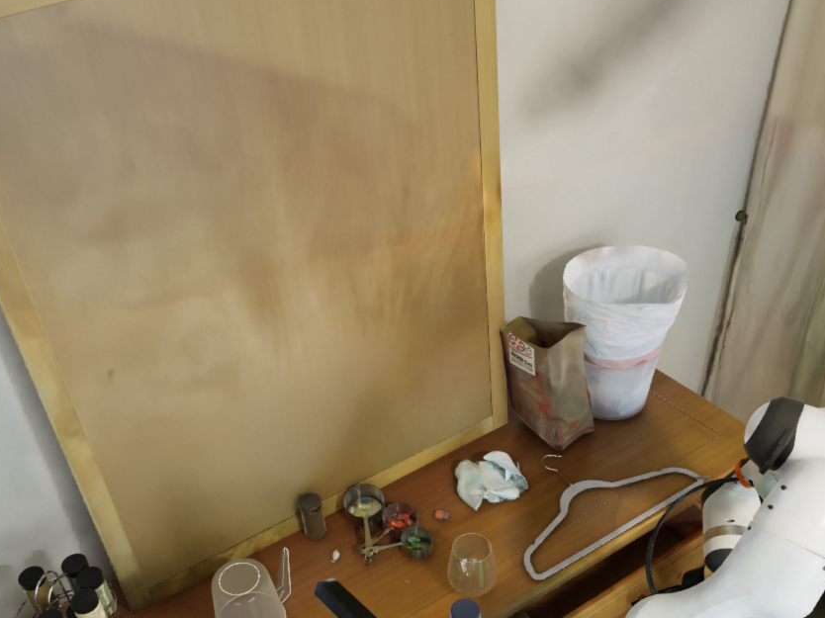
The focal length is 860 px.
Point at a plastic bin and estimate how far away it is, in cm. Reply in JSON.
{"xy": [603, 296], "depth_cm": 189.5}
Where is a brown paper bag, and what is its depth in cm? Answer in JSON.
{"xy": [548, 365], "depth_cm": 170.8}
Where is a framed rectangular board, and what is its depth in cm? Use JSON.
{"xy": [279, 267], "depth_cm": 144.6}
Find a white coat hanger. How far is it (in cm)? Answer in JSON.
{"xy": [569, 492], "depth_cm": 174.7}
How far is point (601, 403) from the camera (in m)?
1.87
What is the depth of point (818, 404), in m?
2.15
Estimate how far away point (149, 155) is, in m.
1.25
